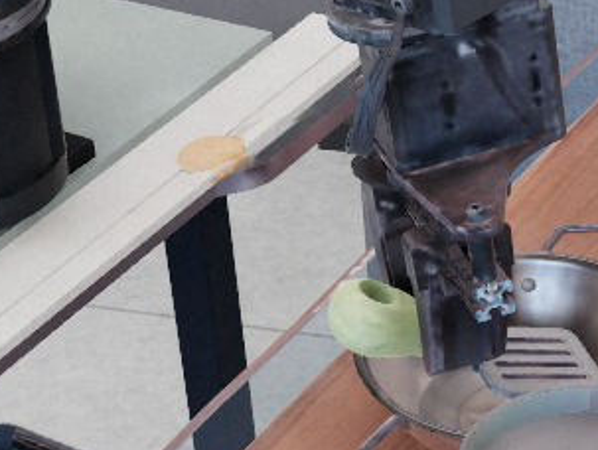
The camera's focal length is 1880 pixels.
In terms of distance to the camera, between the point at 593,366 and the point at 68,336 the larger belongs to the point at 68,336.
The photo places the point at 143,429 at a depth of 1.69 m.
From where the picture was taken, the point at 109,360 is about 1.78 m away.
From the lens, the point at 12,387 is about 1.76 m away.
